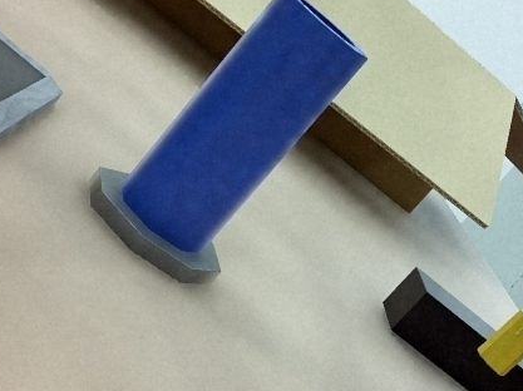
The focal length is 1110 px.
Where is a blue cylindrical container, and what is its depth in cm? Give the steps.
Location: (240, 151)
Edges: (130, 249), (345, 35)
Size in pixels = √((345 - 130)² + (249 - 35)²) = 303 px
Real size ≈ 8.6 cm
Depth = focal length · real size / size in pixels = 1110 · 8.6 / 303 = 31.5 cm
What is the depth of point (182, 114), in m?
0.332
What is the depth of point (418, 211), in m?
0.787
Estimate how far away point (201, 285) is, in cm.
34.3
